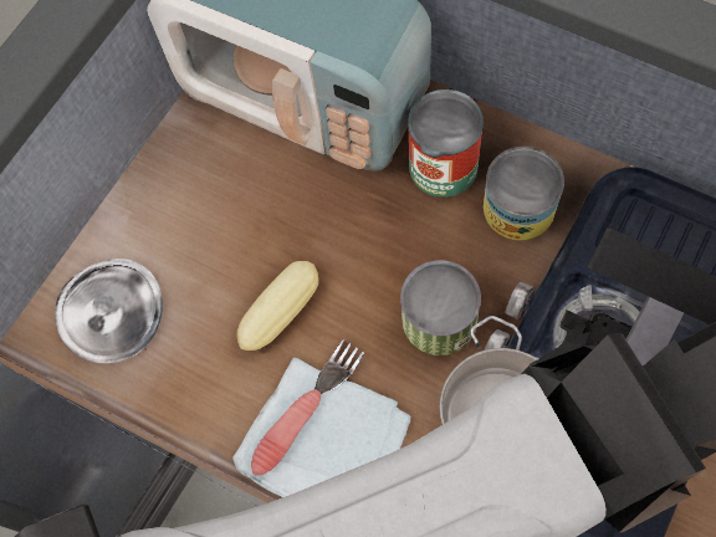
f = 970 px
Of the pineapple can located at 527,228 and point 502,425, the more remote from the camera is the pineapple can located at 527,228.
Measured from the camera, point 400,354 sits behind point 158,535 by 48.0 cm.
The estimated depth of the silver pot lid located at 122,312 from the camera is 82.4 cm.
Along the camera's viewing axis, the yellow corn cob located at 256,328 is 79.3 cm out.
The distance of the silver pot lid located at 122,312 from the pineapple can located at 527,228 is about 35.1 cm.
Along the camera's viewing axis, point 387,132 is 79.1 cm out.
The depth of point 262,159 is 88.3 cm.
